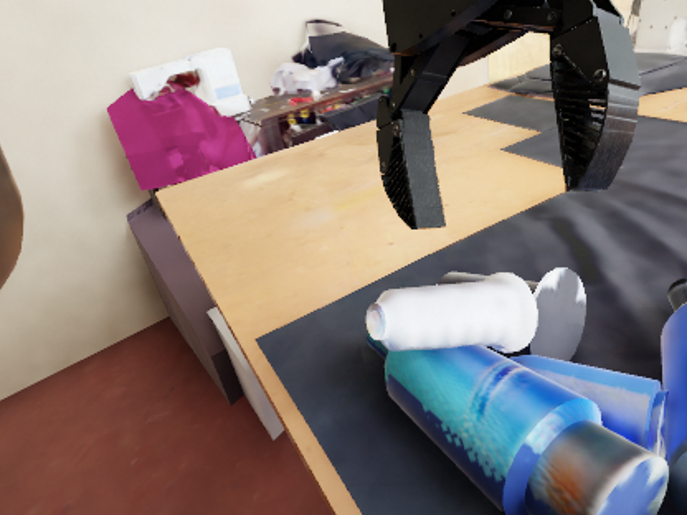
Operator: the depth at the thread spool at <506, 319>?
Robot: 354 mm, roughly.
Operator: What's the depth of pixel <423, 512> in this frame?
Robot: Roughly 325 mm.
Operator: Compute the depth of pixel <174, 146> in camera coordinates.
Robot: The depth is 1809 mm.
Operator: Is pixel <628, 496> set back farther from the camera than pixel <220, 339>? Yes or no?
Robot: no
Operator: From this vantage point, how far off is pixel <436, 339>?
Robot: Estimated at 333 mm.
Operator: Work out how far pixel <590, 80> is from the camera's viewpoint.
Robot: That's 216 mm.
